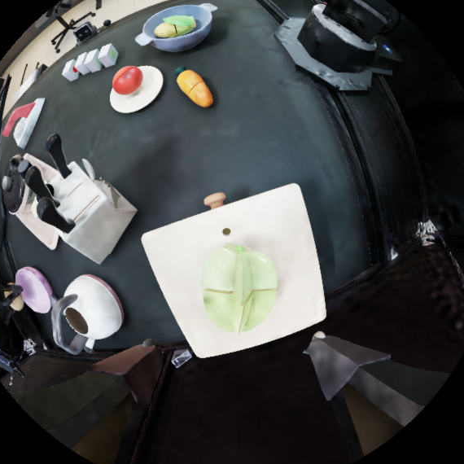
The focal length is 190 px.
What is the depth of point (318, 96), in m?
0.244
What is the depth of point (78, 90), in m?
0.243
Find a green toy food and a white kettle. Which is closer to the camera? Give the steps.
Green toy food: pixel (242, 265), depth ≈ 11.1 cm
White kettle: pixel (84, 308), depth ≈ 21.5 cm
Compare the depths: 11.1 < 21.5
Closer: green toy food
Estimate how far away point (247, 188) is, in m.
0.261
